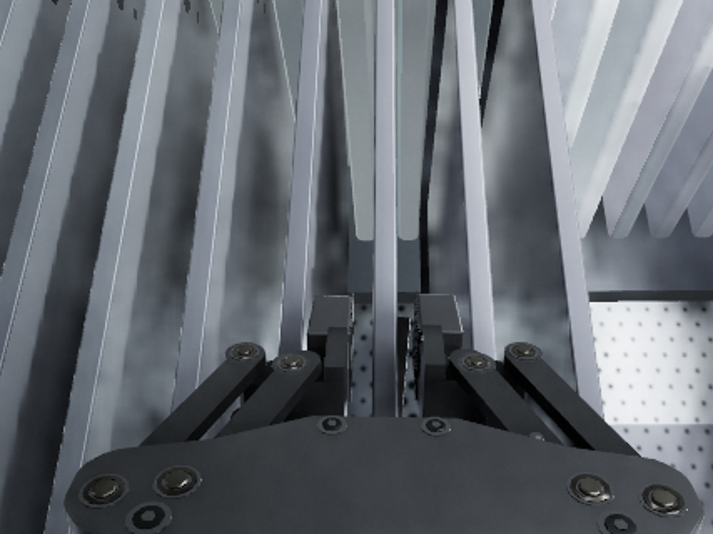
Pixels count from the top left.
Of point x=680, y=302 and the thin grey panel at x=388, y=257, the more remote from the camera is point x=680, y=302.
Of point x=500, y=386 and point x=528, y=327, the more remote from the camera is point x=528, y=327.
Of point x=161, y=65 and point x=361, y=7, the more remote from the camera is point x=361, y=7.
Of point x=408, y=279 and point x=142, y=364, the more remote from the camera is point x=408, y=279.
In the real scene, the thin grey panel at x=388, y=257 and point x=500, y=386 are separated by 59 millimeters, point to point.
